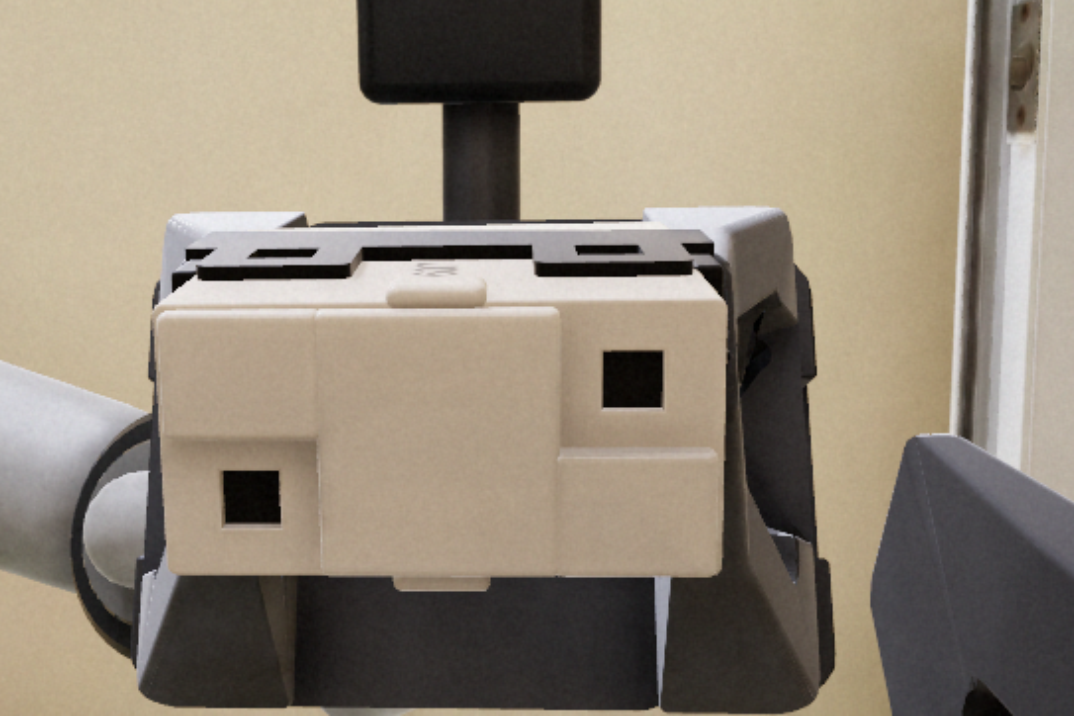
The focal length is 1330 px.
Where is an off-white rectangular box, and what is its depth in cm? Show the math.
Pixel: (540, 396)
Edge pixels: (158, 413), (725, 403)
Apparent size = √((725 - 158)² + (413 - 403)²) = 567 px
True size ≈ 3.9 cm
Depth = focal length · true size / apparent size = 1330 · 3.9 / 567 = 9.1 cm
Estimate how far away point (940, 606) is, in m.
0.075
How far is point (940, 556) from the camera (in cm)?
7.5
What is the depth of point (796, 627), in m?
0.159
